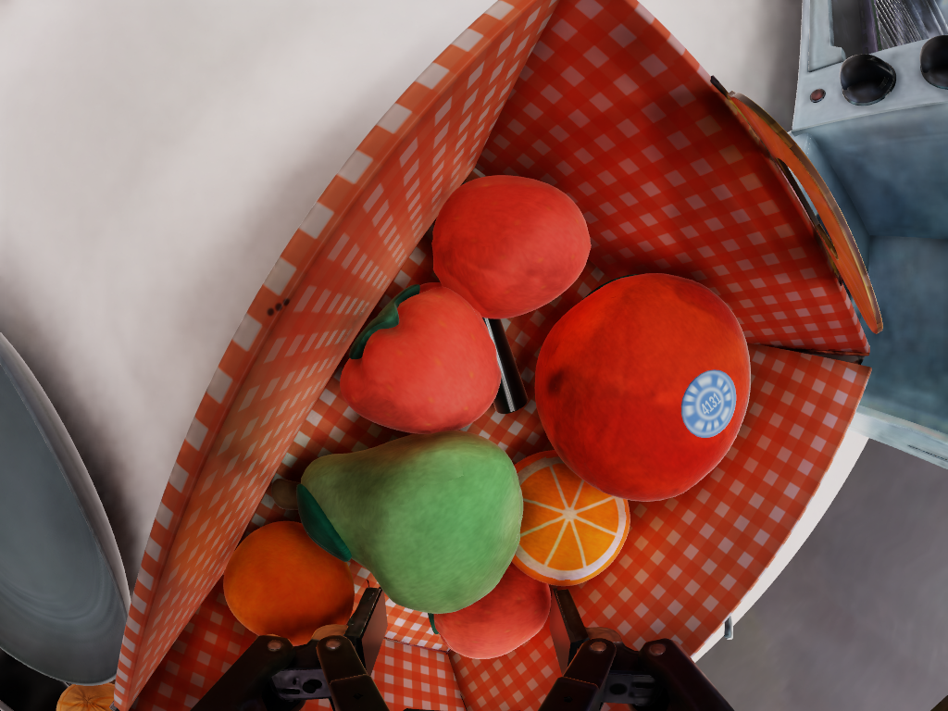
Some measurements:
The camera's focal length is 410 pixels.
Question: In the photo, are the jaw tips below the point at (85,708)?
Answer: No

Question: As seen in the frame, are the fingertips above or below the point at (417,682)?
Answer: Above

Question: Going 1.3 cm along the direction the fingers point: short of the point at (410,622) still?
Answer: Yes

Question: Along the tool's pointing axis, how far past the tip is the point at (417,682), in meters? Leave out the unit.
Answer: 0.006

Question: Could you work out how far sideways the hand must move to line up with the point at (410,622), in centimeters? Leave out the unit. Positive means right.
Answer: -2.9

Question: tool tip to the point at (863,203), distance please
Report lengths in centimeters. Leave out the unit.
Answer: 32.9

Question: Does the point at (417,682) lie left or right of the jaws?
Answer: left

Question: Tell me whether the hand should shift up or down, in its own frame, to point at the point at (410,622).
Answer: down

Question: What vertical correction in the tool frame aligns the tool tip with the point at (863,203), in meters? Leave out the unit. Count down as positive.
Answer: -0.204

